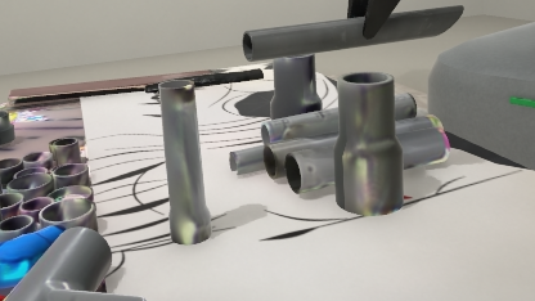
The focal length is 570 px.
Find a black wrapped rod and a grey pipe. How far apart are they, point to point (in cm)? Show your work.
Black wrapped rod: at (197, 80), depth ~ 70.2 cm
Grey pipe: at (401, 31), depth ~ 36.8 cm
Offset across the image ~ 15.4 cm
Depth offset = 70.2 - 36.8 = 33.4 cm
Straight-line distance = sqrt(offset across the image**2 + depth offset**2) = sqrt(15.4**2 + 33.4**2) = 36.8 cm
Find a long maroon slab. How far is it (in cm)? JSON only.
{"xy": [14, 99], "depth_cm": 66.6}
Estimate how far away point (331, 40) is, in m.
0.35
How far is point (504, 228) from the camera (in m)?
0.33
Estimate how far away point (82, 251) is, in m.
0.28
